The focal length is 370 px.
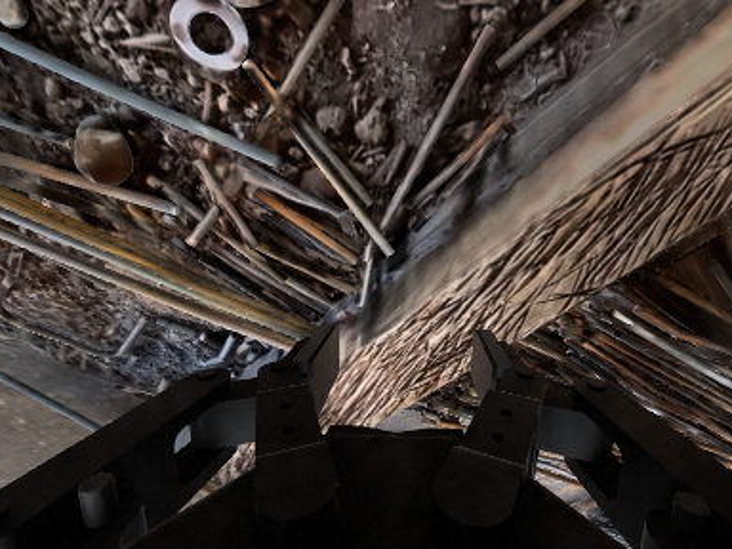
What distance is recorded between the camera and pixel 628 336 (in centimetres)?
24.9

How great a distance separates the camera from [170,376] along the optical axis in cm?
42.7

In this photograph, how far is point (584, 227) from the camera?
0.185 metres

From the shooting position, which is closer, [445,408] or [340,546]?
[340,546]

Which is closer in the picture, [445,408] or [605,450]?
[605,450]

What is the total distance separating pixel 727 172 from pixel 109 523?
10.12 inches

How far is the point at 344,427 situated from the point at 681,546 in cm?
6.6

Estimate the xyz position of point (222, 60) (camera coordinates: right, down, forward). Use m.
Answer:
(-0.077, -0.118, 0.214)

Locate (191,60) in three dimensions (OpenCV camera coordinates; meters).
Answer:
(-0.092, -0.116, 0.211)

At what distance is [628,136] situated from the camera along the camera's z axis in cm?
16.3

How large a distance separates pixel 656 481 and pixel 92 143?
0.969ft

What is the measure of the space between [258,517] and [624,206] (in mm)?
205

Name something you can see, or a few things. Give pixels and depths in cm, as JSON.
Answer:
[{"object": "thin rod", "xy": [464, 155], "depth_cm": 23.3}]

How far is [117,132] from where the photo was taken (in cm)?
23.9

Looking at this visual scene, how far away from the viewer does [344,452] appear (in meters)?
0.076

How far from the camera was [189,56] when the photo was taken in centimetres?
21.0

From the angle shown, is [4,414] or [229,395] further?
[4,414]

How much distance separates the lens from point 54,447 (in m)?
0.532
